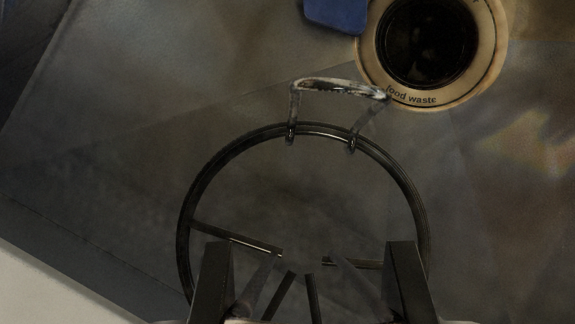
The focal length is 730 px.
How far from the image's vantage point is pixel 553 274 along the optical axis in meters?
0.601

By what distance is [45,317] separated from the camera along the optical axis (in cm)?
45.5

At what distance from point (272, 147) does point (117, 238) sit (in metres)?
0.152

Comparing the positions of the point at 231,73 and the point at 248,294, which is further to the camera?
the point at 231,73

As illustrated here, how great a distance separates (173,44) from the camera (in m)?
0.625

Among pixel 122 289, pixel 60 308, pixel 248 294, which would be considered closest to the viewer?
pixel 248 294

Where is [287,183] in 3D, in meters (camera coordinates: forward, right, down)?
(0.616, 0.000, 0.018)

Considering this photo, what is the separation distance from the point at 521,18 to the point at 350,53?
0.146m

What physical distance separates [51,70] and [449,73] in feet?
1.128

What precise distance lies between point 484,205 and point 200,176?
264mm

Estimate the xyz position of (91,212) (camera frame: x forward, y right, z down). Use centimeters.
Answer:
(62.2, -16.7, 4.3)

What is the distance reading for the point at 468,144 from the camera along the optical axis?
61.2 centimetres

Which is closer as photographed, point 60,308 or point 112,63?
point 60,308

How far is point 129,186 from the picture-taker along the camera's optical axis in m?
0.622

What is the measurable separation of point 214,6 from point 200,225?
24.9 cm

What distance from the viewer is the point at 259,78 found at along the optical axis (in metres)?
0.622

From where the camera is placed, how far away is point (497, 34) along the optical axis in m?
0.616

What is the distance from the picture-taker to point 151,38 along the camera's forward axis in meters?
0.626

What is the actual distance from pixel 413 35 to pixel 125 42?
0.820ft

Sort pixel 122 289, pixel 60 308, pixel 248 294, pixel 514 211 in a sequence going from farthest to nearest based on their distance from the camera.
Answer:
pixel 514 211
pixel 122 289
pixel 60 308
pixel 248 294

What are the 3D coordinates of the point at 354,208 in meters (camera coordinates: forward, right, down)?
(0.613, 0.056, 0.039)

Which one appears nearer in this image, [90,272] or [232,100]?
[90,272]

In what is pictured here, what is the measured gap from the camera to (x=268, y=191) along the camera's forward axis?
61.7 cm
